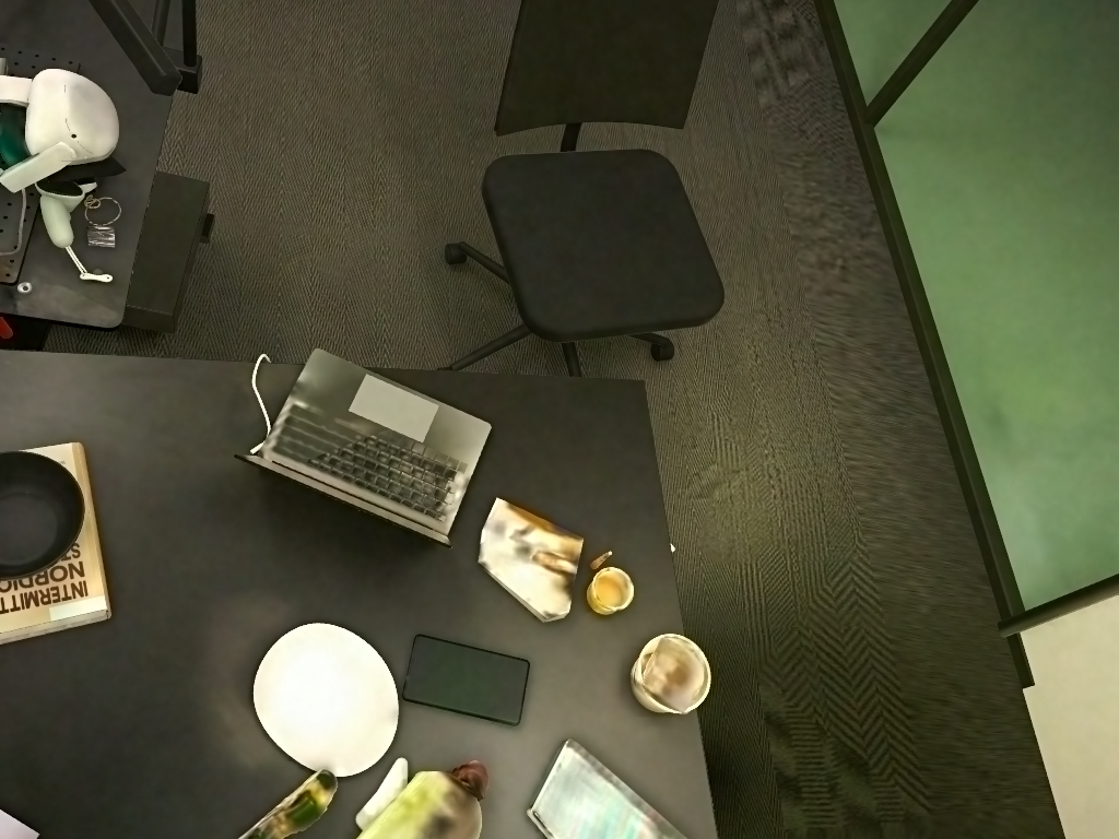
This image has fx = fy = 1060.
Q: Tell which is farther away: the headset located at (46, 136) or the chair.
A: The chair
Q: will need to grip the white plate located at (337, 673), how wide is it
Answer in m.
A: 0.21 metres
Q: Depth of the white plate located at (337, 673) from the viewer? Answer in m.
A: 1.46 metres
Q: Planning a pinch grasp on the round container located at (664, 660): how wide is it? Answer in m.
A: 0.11 metres
